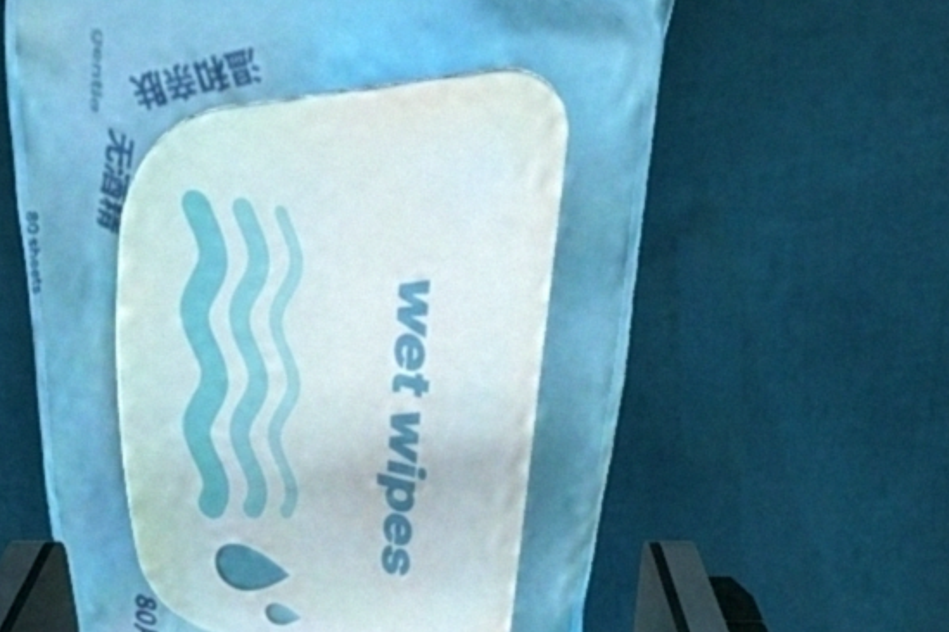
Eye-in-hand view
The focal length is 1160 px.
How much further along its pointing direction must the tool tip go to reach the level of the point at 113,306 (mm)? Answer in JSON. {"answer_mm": 43}
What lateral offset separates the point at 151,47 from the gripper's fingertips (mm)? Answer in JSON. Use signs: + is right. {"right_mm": -33}
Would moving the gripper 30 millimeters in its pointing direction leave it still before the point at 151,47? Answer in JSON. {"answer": true}
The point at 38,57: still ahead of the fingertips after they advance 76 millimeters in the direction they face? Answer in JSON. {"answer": false}
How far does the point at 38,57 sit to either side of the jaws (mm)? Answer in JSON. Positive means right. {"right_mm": -52}
